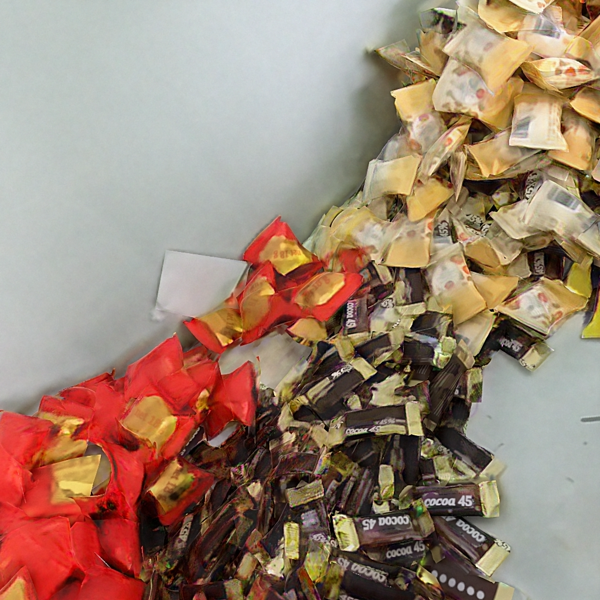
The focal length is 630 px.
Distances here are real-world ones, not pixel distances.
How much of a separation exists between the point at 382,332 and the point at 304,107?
0.780 ft

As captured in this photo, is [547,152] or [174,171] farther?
[174,171]

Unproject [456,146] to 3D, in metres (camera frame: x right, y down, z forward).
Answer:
(0.134, -0.131, 0.538)

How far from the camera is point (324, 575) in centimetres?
40.3

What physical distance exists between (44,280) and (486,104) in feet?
1.303

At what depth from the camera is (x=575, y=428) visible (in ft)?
1.432

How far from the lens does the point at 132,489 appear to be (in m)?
0.501

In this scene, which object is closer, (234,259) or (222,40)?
(222,40)

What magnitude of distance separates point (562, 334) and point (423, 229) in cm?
14.2

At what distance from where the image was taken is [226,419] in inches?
21.64

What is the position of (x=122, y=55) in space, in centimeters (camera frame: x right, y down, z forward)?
(-13.8, -18.9, 49.0)

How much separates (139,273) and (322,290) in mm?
172

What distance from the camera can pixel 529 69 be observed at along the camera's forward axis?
49.6 cm

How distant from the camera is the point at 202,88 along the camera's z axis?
1.765 ft

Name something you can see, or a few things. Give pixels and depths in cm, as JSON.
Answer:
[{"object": "cream packet", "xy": [529, 108], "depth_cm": 50.2}, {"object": "dark chocolate bar", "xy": [448, 501], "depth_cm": 42.8}, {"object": "white rectangular sheet", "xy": [203, 277], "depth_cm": 61.0}]

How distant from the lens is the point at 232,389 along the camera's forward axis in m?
0.551

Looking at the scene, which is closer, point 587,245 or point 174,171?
point 587,245

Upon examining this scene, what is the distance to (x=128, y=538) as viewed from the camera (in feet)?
1.637
